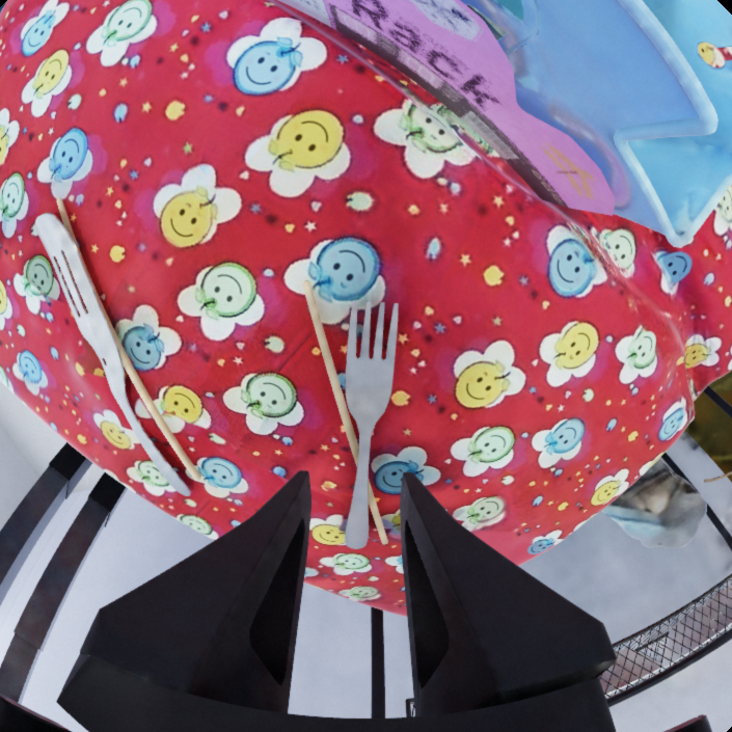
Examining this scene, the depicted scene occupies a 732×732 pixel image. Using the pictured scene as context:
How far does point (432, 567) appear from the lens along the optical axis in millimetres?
60

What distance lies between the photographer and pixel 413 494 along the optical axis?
0.085m

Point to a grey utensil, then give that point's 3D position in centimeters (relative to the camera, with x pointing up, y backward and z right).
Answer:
[98,334], at (1.7, -15.2, -14.4)

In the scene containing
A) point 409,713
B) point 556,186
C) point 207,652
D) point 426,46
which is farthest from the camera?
point 409,713

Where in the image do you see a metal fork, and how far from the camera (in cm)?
[363,401], 17.5 cm

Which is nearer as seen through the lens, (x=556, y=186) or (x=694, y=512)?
(x=556, y=186)

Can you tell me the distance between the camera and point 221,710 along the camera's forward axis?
0.023 meters

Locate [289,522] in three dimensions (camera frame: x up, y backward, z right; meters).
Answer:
(-0.036, -0.075, -0.018)

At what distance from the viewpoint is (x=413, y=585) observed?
8.1 cm

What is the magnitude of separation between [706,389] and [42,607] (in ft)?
3.405

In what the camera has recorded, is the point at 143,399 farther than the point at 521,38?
Yes

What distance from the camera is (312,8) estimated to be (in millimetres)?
92

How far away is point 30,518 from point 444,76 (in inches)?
27.37

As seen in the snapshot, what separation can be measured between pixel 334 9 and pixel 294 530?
174 mm

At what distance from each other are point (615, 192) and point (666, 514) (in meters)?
0.502

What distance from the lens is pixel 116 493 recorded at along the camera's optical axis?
1.631 ft

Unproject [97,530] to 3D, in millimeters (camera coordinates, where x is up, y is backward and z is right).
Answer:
(-272, -423, -448)

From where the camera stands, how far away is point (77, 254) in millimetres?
130

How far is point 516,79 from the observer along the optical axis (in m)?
0.076
